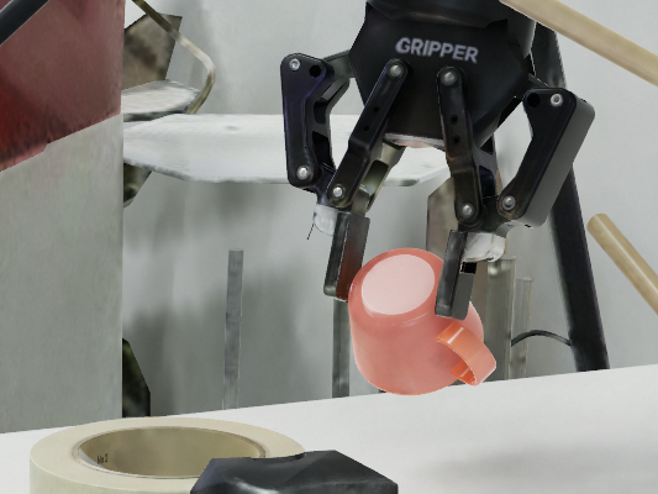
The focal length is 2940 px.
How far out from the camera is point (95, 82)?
2096 millimetres

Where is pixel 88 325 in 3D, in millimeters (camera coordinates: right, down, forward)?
(-174, 57, 2124)

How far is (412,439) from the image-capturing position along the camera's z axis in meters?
1.356

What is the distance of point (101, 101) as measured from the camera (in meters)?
2.111

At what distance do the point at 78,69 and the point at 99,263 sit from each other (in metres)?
0.154

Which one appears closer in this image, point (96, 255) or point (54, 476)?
point (54, 476)

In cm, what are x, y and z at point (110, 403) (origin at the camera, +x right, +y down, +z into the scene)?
(-16.2, 11.6, 217.3)

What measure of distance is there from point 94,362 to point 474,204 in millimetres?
940

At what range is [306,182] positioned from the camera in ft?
4.157

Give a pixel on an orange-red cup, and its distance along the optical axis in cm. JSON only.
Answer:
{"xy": [408, 330], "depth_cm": 124.4}

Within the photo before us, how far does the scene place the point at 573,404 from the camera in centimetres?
142.6

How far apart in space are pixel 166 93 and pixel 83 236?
23.14 inches

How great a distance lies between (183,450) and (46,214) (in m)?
0.784

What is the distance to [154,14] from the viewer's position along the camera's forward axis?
100.18 inches

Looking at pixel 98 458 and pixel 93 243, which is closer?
pixel 98 458

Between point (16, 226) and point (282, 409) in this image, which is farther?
point (16, 226)

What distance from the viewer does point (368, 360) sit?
4.156 feet

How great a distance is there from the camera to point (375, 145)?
1.255 m
